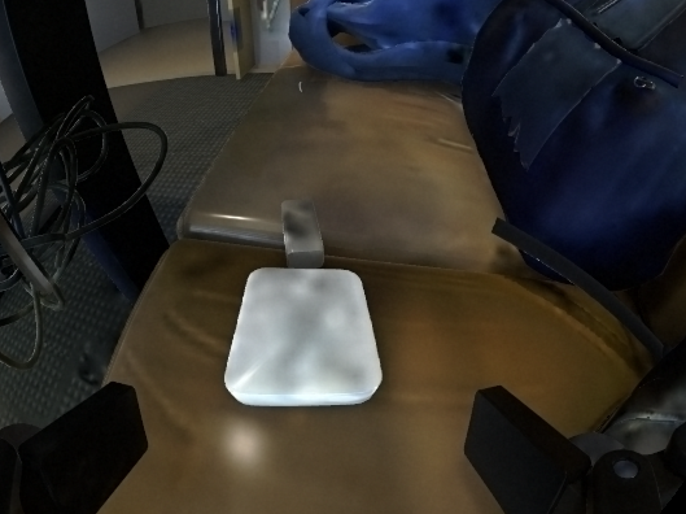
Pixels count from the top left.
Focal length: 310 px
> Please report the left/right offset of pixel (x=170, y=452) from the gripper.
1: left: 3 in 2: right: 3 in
1
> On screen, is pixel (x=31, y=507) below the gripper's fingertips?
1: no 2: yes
2
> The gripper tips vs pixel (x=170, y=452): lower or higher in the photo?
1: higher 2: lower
1
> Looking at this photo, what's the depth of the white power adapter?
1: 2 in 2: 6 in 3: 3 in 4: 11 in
2
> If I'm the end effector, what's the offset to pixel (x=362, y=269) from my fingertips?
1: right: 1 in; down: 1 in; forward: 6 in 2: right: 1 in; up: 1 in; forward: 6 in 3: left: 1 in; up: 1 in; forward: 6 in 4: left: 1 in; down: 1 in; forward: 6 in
2
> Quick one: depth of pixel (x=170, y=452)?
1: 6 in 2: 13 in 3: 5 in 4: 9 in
3
